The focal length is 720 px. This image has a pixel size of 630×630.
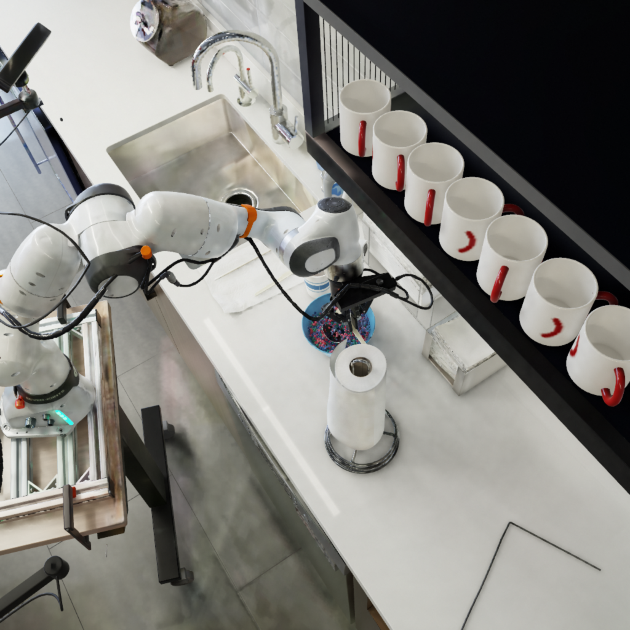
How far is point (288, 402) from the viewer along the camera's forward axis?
5.491 feet

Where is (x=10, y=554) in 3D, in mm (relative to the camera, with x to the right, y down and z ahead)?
(-1014, 797, 2386)

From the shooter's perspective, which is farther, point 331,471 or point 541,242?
point 331,471

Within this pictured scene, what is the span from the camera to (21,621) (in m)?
2.270

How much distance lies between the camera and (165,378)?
8.896 feet

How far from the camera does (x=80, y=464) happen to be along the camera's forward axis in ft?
5.497

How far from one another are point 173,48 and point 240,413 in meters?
1.259

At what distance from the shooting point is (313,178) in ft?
6.719

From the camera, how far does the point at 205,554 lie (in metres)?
2.350

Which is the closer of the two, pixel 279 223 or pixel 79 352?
pixel 279 223

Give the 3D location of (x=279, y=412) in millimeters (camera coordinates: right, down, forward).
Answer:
(-83, 226, 1661)

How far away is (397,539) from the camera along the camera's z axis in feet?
4.892

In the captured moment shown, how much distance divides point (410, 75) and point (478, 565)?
1.012 metres

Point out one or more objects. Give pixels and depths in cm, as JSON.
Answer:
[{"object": "paper towel roll", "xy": [359, 390], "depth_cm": 132.3}, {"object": "mug", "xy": [570, 304], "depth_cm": 99.9}]

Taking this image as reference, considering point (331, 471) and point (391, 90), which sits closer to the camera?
point (391, 90)

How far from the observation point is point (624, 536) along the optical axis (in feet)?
4.817

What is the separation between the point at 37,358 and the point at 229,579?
1198 mm

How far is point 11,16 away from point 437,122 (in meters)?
1.982
